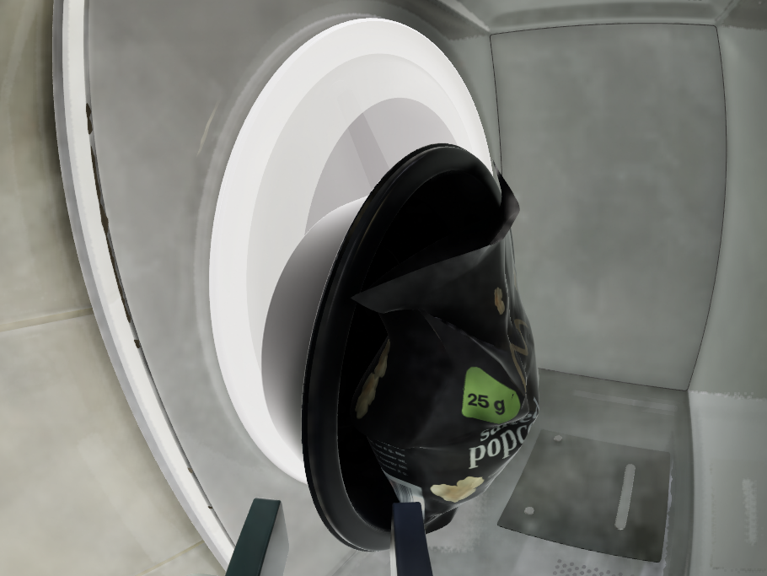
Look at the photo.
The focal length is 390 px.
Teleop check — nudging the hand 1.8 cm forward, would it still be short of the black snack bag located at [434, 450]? Yes
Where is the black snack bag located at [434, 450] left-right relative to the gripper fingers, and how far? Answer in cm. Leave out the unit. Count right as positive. +3.1
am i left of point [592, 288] Yes
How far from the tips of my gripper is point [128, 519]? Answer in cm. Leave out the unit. 13.9
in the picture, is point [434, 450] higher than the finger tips Yes
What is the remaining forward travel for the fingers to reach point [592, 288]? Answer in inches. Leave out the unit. 9.8
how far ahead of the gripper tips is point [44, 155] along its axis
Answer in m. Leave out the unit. 0.038
